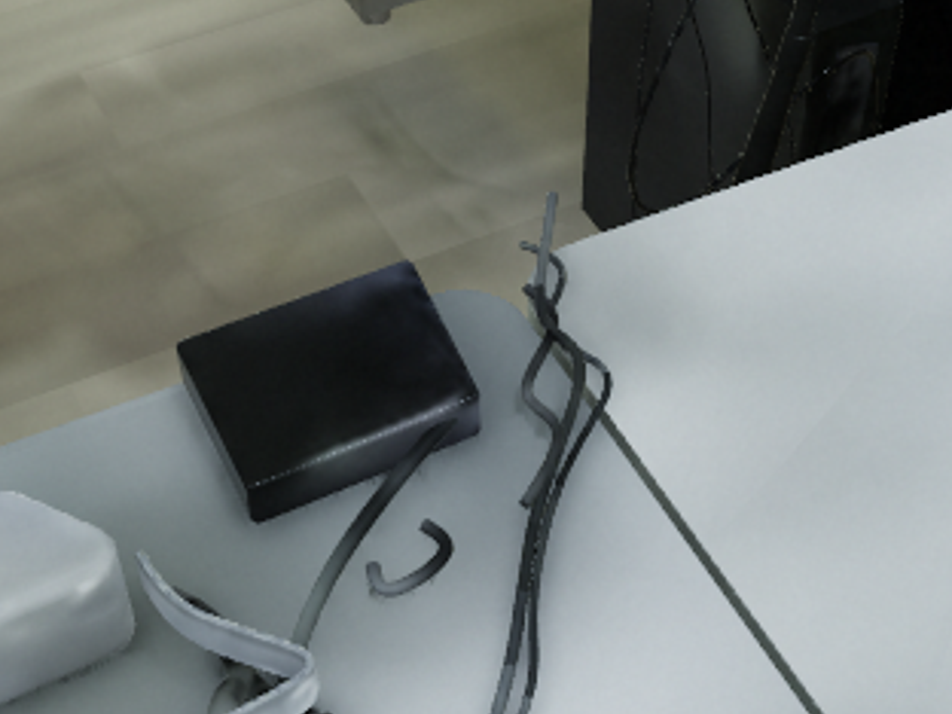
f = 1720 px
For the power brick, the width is 11.9 centimetres.
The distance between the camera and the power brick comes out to 77.7 centimetres.
